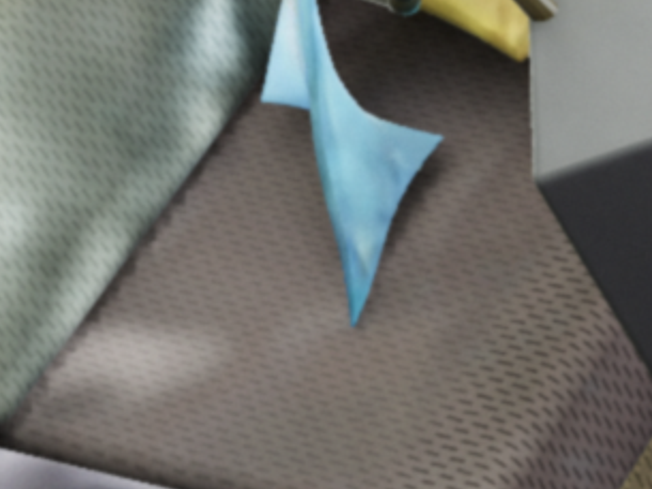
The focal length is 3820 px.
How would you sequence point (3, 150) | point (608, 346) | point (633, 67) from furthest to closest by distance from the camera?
point (3, 150) → point (608, 346) → point (633, 67)

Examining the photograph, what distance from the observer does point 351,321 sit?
323.3 centimetres

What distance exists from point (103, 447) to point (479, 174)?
40.0 centimetres

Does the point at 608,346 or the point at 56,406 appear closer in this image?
the point at 608,346

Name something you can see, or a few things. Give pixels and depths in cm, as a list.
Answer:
- blue cloth (368,150): 328.0 cm

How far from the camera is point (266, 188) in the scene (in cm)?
341.9

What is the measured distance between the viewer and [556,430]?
3.073 meters

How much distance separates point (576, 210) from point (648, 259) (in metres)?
0.065

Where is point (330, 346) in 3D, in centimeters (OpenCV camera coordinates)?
(0.4, 8.7, 323.2)

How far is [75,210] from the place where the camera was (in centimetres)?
337.1

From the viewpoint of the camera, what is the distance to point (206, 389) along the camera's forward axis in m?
3.267

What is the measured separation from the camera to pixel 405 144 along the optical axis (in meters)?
3.304

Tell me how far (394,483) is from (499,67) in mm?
475

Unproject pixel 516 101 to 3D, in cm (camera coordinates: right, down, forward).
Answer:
(16.7, -12.6, 334.3)

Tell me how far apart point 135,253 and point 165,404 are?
21.1 centimetres

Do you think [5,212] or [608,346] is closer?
[608,346]

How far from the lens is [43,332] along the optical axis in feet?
10.987

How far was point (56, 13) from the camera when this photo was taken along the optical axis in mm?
3356
